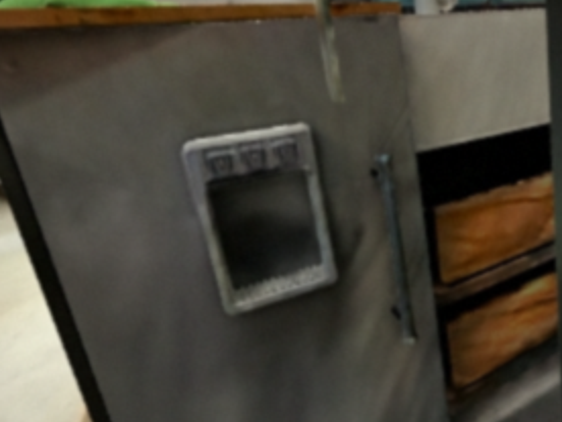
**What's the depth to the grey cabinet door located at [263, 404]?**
The grey cabinet door located at [263, 404] sits about 18.1 in away.

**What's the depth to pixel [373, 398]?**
Pixel [373, 398] sits about 18.7 in away.

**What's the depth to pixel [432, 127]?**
Pixel [432, 127] sits about 16.7 in away.

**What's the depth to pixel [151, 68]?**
Pixel [151, 68] sits about 14.7 in away.

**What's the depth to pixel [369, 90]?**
Pixel [369, 90] sits about 15.3 in away.

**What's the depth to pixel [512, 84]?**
Pixel [512, 84] sits about 16.9 in away.

